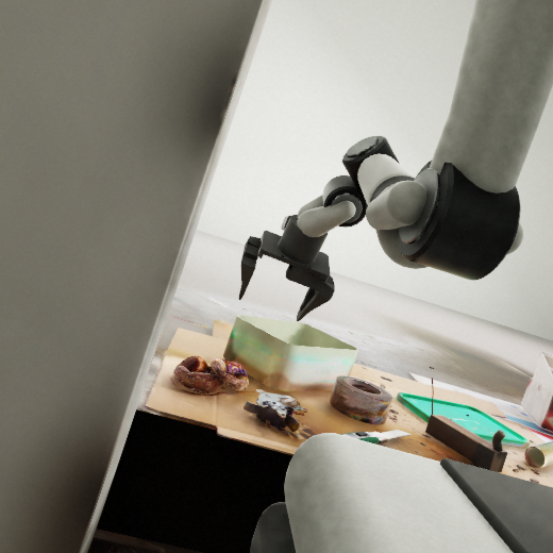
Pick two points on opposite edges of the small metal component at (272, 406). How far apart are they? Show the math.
Physical size ≈ 6.1 cm
Edges: (258, 395), (298, 426)
Size in the image = √((298 - 258)² + (426 - 395)²) = 51 px
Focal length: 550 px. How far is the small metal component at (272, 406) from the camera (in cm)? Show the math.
Depth = focal length · physical size / size in the image = 550 · 6.1 / 51 = 65.8 cm
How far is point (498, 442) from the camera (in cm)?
71.8
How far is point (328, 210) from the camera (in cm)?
71.4
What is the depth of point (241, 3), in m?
0.401
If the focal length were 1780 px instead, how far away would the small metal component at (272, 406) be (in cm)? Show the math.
Depth = focal length · physical size / size in the image = 1780 · 6.1 / 51 = 212.9 cm
